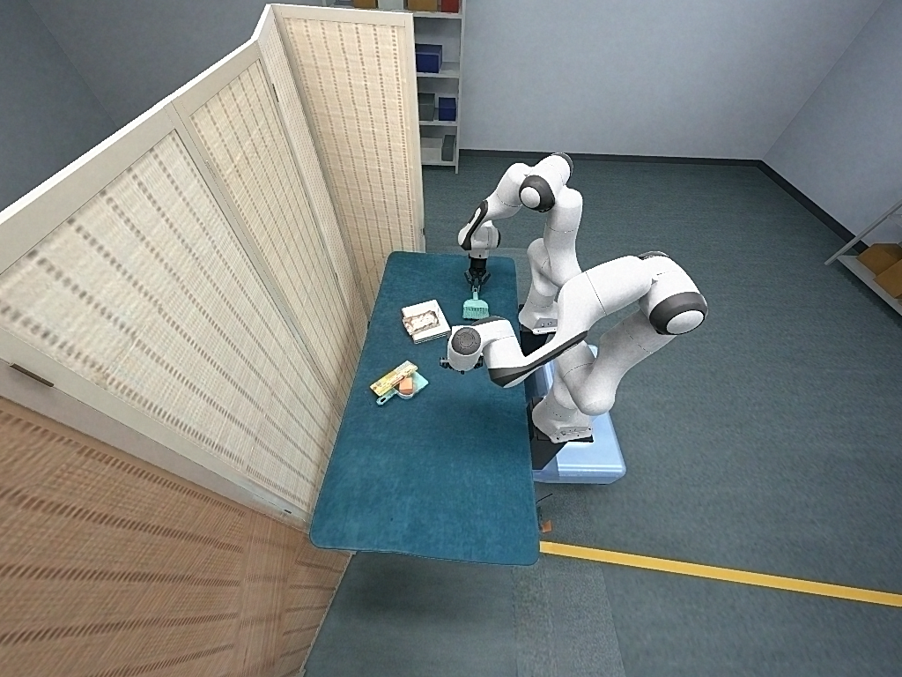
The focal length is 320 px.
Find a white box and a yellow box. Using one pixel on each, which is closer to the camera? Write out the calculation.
White box: at (430, 332), depth ≈ 143.5 cm
Yellow box: at (401, 375), depth ≈ 125.5 cm
Depths: 125.5 < 143.5
Closer to the camera: yellow box
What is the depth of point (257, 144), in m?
0.807
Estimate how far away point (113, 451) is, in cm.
44.7
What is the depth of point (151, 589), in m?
0.556
